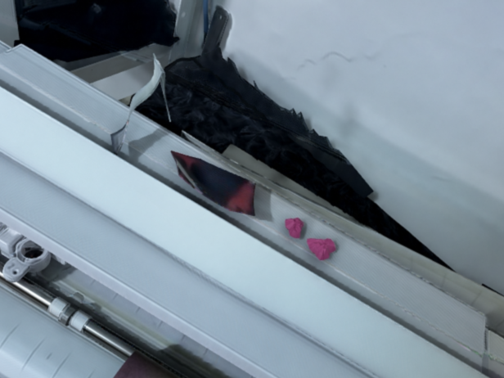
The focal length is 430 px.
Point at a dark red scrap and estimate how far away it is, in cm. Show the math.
Location: (232, 191)
Edges: (176, 168), (253, 201)
Size in pixels = sqrt((253 - 176)^2 + (201 - 168)^2) = 84 px
Actual size: about 5.6 cm
Distance from the camera = focal length * actual size / size in pixels = 430 * 5.6 / 84 = 28.7 cm
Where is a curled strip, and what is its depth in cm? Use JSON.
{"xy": [119, 137], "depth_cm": 29.3}
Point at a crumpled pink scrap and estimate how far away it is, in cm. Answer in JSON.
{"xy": [323, 252], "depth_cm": 29.6}
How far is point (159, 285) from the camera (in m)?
0.253
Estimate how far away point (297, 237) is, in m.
0.301
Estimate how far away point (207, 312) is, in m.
0.251
